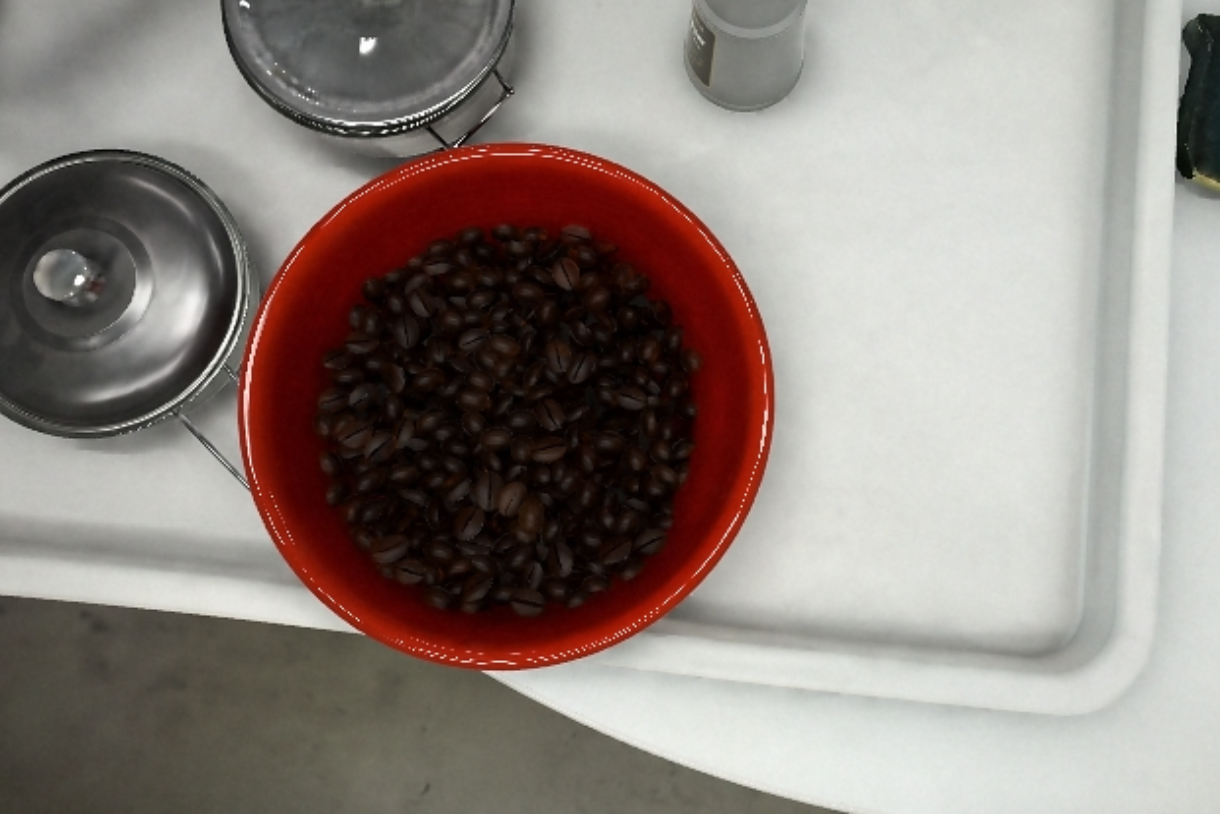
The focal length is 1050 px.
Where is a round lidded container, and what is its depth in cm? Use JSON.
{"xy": [69, 266], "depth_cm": 32.8}
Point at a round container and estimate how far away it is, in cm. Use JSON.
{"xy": [234, 358], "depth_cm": 36.3}
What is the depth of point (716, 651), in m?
0.340
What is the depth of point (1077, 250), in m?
0.394
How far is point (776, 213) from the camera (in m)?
0.392
